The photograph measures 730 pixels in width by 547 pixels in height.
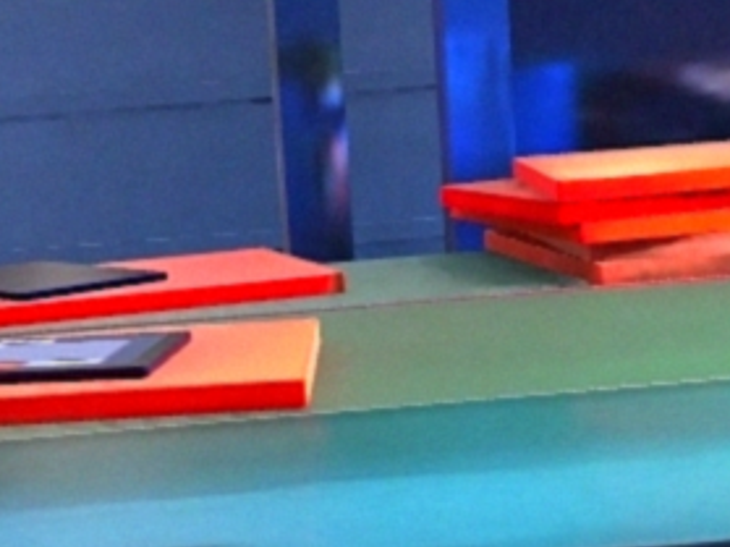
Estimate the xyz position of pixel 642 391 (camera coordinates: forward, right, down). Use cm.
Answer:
(134.7, 17.8, 7.6)

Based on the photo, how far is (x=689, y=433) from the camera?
47.37 inches

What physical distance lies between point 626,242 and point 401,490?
85.4 cm

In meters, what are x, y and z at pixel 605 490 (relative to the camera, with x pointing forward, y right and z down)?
(1.068, 0.123, 0.111)

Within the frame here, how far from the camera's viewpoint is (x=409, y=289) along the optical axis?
1957 mm

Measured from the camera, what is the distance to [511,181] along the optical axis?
218.0cm

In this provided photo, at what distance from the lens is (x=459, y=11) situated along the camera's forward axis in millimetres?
2569

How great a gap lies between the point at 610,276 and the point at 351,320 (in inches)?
10.52

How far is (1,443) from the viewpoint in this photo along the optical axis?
50.89 inches

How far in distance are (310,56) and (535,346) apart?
1057 millimetres

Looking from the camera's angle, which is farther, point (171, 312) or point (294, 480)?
point (171, 312)

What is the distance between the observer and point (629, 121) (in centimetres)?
270.8

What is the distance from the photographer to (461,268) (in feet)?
6.895

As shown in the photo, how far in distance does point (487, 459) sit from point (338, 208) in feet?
4.678

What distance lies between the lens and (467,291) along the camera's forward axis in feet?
6.267

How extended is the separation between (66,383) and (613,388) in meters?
0.364

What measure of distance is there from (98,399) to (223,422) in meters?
0.091

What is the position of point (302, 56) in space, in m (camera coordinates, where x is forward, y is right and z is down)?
(2.546, -0.077, -0.267)

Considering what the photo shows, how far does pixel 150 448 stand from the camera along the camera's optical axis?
124.8 cm
